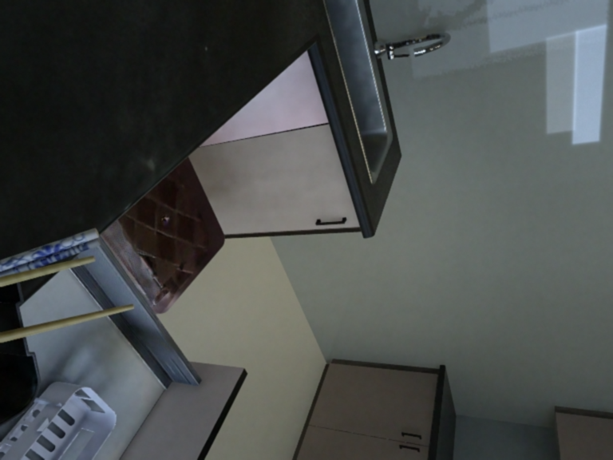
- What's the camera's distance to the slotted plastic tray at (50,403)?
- 0.57 metres.
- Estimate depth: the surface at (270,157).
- 1.38 metres.
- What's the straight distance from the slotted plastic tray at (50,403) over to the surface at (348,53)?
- 1.36 metres.
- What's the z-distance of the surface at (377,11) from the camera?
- 1.51 metres.
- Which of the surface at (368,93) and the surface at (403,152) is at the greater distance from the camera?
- The surface at (403,152).
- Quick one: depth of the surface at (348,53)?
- 1.48 metres.
